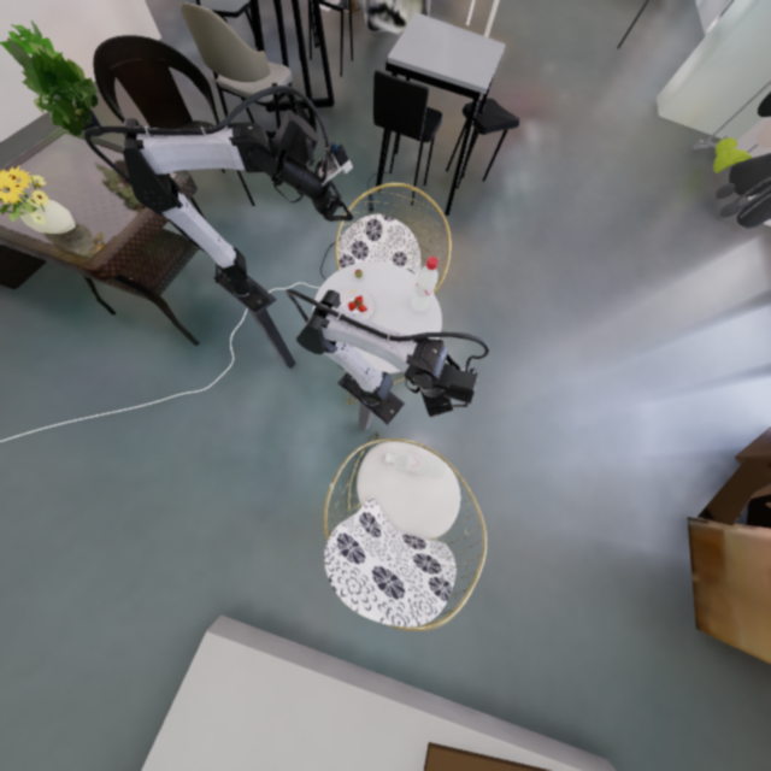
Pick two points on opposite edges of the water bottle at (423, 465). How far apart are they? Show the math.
Physical size ~ 23.4 cm
Opposite edges: (385, 456), (445, 471)
Apparent size = sqrt((445 - 385)**2 + (471 - 456)**2) = 62 px
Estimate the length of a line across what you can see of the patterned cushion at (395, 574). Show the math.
Physical size ~ 34.5 cm
Opposite edges: (331, 532), (444, 606)
Apparent size = sqrt((444 - 331)**2 + (606 - 532)**2) = 135 px
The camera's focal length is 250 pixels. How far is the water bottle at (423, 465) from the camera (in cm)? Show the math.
Distance from the camera = focal length * physical size / apparent size = 250 * 23.4 / 62 = 94.4 cm
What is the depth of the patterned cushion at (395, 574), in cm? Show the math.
Distance from the camera = focal length * physical size / apparent size = 250 * 34.5 / 135 = 63.9 cm
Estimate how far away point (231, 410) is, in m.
1.46
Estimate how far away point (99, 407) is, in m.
1.39
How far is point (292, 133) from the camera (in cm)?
53.7
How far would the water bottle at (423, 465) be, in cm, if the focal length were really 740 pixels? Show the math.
Distance from the camera = focal length * physical size / apparent size = 740 * 23.4 / 62 = 279.3 cm
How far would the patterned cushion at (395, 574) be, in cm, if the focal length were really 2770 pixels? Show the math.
Distance from the camera = focal length * physical size / apparent size = 2770 * 34.5 / 135 = 707.9 cm
